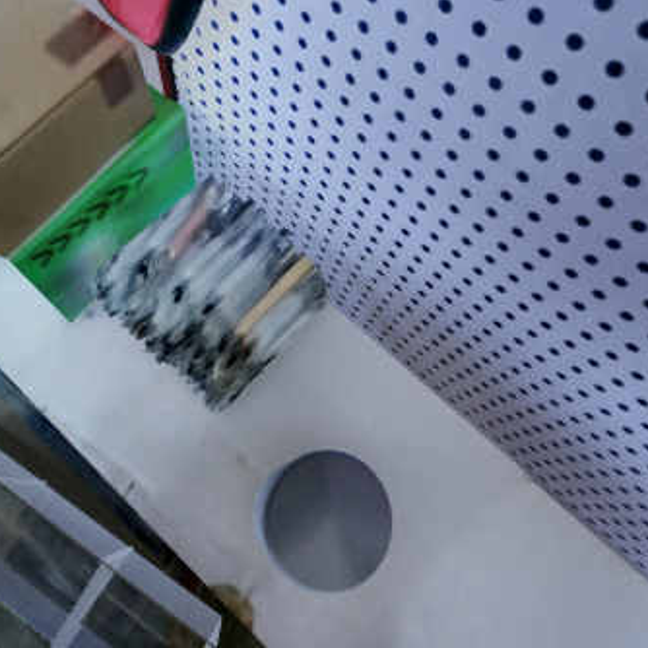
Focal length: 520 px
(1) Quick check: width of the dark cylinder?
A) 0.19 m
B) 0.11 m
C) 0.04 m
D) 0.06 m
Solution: D)
